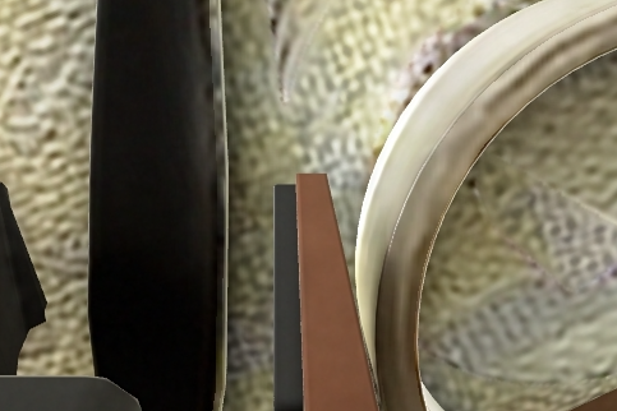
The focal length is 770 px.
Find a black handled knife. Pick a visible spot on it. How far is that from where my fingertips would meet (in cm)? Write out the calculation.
Where the fingertips would meet: at (150, 248), depth ≈ 11.2 cm
Black handled knife: at (176, 133), depth ≈ 11.5 cm
Ahead = object depth - fingertip depth = 11.5 - 11.2 = 0.3 cm
Right of the fingertips ≈ 0.3 cm
Down from the fingertips ≈ -1.7 cm
Total distance = √(ahead² + right² + down²) = √(0.3² + 0.3² + (-1.7)²) = 1.8 cm
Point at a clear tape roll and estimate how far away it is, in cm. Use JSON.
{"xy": [440, 138], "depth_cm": 9.8}
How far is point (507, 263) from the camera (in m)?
0.130
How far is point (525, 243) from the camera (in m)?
0.130
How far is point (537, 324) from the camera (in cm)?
13.2
